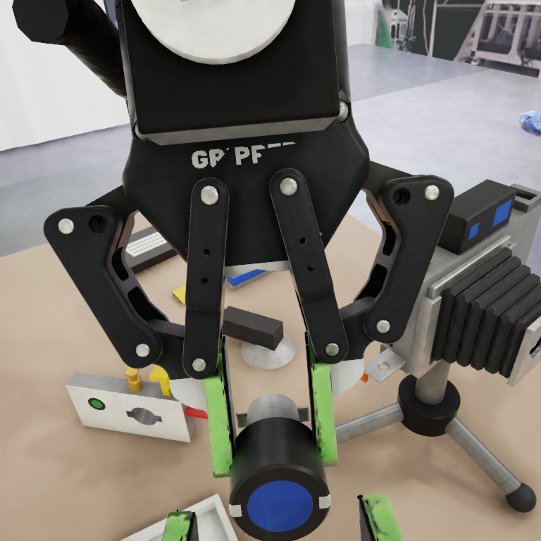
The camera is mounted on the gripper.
Does the hand's line of travel pass the lens @ <264, 483> at a distance of 0.023 metres or less?
yes
Follow the gripper's pointing line: does it get within 0.02 metres of the flash gun @ <263, 334>?
no
The spot at <86, 41> and the spot at <152, 354>, which one is more close to the robot fingers?
the spot at <152, 354>
